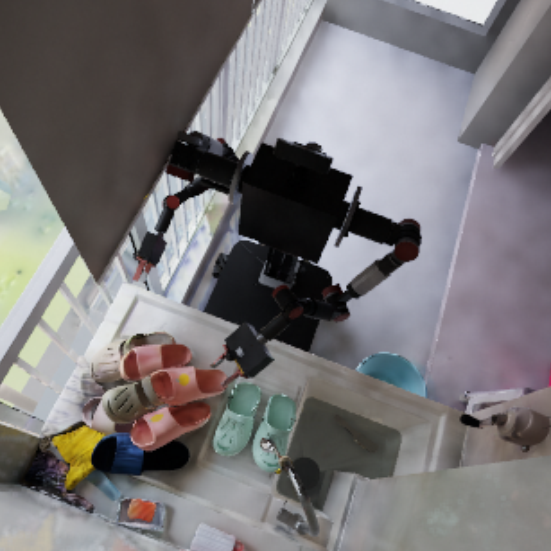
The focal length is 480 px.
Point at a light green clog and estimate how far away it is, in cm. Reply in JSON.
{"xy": [239, 420], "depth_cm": 145.5}
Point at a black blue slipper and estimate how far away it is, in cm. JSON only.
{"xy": [169, 456], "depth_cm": 143.2}
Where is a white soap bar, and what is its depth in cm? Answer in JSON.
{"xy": [212, 541], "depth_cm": 131.9}
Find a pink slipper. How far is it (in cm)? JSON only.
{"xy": [187, 390], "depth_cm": 141.8}
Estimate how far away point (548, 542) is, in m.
0.569
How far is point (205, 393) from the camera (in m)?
1.470
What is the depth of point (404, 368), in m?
2.512
